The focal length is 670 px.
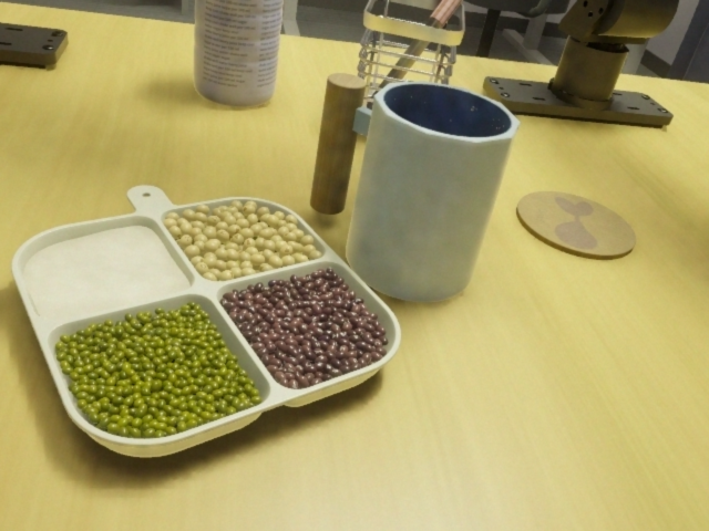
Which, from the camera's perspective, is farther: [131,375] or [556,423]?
[556,423]

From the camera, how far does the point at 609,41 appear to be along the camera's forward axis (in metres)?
0.665

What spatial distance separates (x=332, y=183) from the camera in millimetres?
428

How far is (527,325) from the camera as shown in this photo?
1.300ft

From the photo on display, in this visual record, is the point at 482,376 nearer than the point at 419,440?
No

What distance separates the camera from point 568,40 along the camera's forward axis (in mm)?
684

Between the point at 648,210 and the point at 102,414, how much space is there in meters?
0.457

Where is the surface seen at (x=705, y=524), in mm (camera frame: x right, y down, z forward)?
(156, 116, 297)

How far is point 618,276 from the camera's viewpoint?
459 millimetres

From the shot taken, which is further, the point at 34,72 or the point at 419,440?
the point at 34,72

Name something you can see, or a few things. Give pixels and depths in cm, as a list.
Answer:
- round tan coaster (551, 209): 51.3 cm
- silver wire basket (421, 33): 51.9 cm
- light blue mug (415, 188): 35.5 cm

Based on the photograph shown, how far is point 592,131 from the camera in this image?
2.237ft

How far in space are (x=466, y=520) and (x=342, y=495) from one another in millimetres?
53

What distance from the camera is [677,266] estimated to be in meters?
0.483

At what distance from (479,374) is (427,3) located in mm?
387

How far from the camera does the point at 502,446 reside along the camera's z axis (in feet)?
1.037

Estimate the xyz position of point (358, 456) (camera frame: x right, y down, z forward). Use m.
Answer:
(0.002, 0.085, 0.298)

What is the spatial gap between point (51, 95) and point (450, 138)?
1.217 feet
